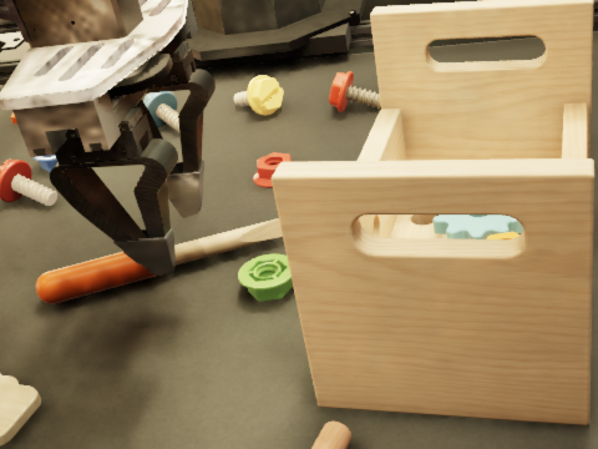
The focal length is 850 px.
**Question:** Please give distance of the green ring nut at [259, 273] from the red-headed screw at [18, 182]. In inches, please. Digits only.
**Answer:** 9.4

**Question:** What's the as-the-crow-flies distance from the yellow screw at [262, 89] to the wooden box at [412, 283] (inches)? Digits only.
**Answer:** 15.1

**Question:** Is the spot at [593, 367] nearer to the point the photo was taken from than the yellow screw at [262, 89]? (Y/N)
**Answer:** Y

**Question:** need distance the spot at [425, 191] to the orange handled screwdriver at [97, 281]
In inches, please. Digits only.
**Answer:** 10.2

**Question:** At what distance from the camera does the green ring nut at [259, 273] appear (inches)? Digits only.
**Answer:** 19.6

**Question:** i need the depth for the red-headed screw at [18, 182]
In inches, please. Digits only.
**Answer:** 25.2

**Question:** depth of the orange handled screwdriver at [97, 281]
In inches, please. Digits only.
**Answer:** 20.4

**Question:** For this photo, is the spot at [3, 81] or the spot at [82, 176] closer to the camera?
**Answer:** spot at [82, 176]

